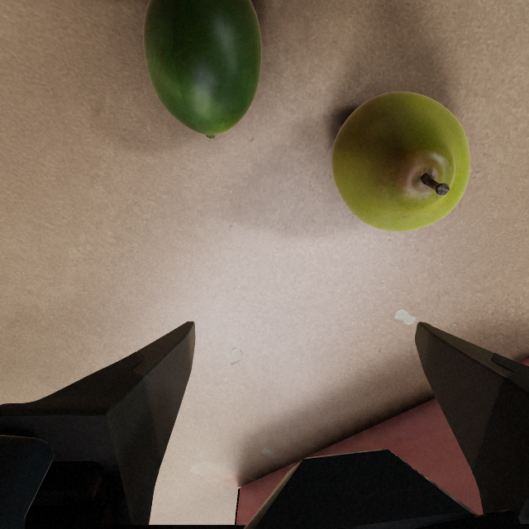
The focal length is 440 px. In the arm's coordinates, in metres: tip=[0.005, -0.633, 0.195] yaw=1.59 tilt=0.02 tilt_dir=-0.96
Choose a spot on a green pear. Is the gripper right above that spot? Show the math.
Green pear: pixel (399, 150)
Spot straight below the gripper: (289, 193)
Gap right in the image ≈ 0.046 m
Gap up in the image ≈ 0.048 m
Image right, in the arm's axes = (cos(yaw), sin(yaw)) = (cos(1.59), sin(1.59)) = (-0.019, 1.000)
Image up, in the arm's axes = (-sin(yaw), cos(yaw)) = (-1.000, -0.019)
Move = gap right · image right + gap up · image up = 0.046 · (-0.019, 1.000) + 0.048 · (-1.000, -0.019) = (-0.049, 0.045) m
Target = tip + move = (0.005, -0.633) + (-0.049, 0.045) = (-0.044, -0.588) m
Distance to move = √((-0.049)² + 0.045²) = 0.067 m
Lined up (within 0.02 m)? 0.067 ≥ 0.02, so no
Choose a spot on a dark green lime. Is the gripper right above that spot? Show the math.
Dark green lime: pixel (186, 49)
Spot straight below the gripper: (289, 193)
Gap right in the image ≈ -0.050 m
Gap up in the image ≈ 0.089 m
Image right, in the arm's axes = (cos(yaw), sin(yaw)) = (cos(1.59), sin(1.59)) = (-0.019, 1.000)
Image up, in the arm's axes = (-sin(yaw), cos(yaw)) = (-1.000, -0.019)
Move = gap right · image right + gap up · image up = -0.050 · (-0.019, 1.000) + 0.089 · (-1.000, -0.019) = (-0.088, -0.052) m
Target = tip + move = (0.005, -0.633) + (-0.088, -0.052) = (-0.083, -0.685) m
Distance to move = √((-0.088)² + (-0.052)²) = 0.102 m
Lined up (within 0.02 m)? 0.102 ≥ 0.02, so no
